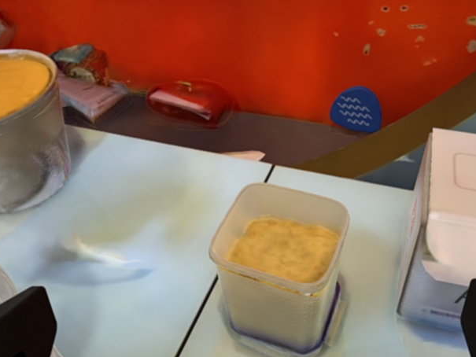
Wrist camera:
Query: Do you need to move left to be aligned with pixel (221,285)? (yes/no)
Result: Yes
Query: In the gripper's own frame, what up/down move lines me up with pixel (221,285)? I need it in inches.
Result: Down: 8.4 in
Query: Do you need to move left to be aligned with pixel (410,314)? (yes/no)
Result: No
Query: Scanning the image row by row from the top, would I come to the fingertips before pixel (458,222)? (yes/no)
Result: No
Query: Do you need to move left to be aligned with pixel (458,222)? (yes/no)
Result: No
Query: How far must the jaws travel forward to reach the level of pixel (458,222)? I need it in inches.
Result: About 8.6 in
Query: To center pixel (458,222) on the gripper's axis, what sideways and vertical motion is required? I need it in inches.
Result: Right: 6.4 in / down: 4.9 in
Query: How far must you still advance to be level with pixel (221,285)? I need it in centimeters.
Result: About 23.9 cm
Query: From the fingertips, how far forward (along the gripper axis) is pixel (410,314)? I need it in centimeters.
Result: About 25.6 cm
